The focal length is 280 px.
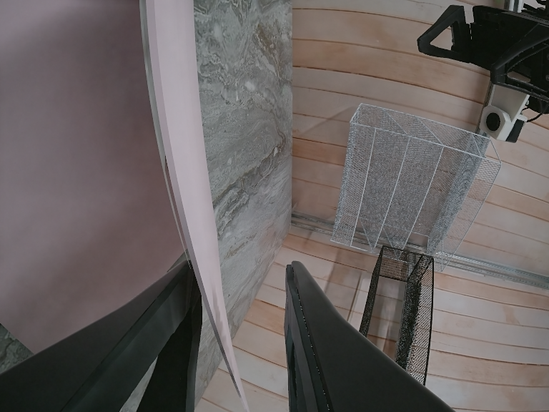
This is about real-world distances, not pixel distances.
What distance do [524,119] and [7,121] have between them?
17.20 inches

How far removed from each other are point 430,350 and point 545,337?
0.445 metres

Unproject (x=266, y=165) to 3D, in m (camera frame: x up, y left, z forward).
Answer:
(0.074, 0.015, 0.505)

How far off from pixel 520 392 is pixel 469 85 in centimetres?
77.1

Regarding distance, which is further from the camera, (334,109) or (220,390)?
(334,109)

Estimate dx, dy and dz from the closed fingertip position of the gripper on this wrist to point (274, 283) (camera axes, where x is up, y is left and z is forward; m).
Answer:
(-0.179, -0.010, 0.621)

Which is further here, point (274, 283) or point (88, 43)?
point (274, 283)

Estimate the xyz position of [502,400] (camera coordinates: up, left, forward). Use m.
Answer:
(-0.483, -0.565, 0.402)

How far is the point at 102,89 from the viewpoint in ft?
0.521

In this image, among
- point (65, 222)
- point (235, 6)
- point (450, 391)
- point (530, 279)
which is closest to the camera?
point (65, 222)

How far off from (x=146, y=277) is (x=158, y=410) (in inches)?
8.71

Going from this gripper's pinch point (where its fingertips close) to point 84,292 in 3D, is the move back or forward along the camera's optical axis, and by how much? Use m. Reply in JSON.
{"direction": "forward", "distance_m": 0.095}

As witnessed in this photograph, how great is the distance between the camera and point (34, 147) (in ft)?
0.400

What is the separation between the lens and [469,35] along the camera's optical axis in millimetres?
209

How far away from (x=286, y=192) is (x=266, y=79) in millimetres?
311

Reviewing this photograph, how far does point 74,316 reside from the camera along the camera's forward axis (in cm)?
17.0

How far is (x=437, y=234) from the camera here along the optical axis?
586mm

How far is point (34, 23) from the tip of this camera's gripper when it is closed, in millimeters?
181

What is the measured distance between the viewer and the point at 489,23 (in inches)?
7.31

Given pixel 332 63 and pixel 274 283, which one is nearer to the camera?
pixel 332 63

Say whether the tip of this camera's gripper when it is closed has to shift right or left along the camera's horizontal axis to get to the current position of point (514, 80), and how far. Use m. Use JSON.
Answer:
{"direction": "right", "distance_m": 0.189}

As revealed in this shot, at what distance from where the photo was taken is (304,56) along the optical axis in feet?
1.839

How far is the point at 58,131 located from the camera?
0.135m

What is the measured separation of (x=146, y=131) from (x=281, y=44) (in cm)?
32.9

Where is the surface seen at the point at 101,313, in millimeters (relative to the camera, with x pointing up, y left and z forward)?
(-94, 152, 200)

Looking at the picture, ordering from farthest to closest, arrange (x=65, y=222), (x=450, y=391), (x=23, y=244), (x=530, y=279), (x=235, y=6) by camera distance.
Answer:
(x=530, y=279) > (x=450, y=391) > (x=235, y=6) > (x=65, y=222) > (x=23, y=244)

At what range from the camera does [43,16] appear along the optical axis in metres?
0.095
